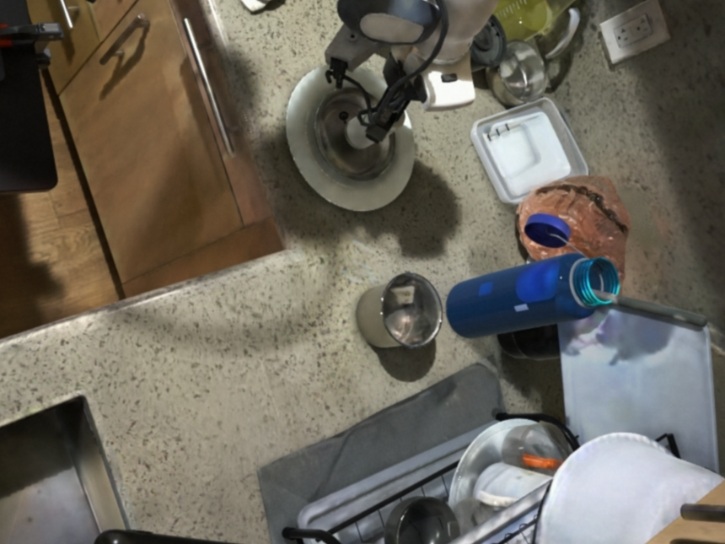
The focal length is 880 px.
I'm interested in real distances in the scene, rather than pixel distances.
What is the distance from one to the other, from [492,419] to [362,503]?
269 millimetres

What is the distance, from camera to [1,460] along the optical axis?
3.673 ft

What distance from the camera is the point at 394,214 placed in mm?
1324

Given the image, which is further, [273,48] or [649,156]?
[649,156]

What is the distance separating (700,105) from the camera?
1.347 metres

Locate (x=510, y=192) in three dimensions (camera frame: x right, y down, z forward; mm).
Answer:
(244, -131, 1437)

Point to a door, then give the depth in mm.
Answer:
[149,166], 1581 mm

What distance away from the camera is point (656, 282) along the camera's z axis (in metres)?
1.507

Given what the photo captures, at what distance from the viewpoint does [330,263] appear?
1.248m

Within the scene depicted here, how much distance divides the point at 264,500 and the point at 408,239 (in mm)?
442

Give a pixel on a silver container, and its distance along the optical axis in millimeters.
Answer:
(403, 301), 1299 millimeters

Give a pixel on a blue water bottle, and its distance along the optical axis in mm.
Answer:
[494, 298], 1249 mm

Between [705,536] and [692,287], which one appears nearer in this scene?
[705,536]

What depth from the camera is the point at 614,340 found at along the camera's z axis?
1163mm

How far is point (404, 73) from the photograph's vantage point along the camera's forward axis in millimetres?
1065

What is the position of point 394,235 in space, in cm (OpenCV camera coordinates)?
(4.9, -5.5, 131.8)

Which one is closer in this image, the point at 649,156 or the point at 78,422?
the point at 78,422

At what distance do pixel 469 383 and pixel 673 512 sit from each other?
0.480 m

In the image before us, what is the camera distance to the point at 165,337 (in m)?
1.098

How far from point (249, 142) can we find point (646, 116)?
0.661 meters
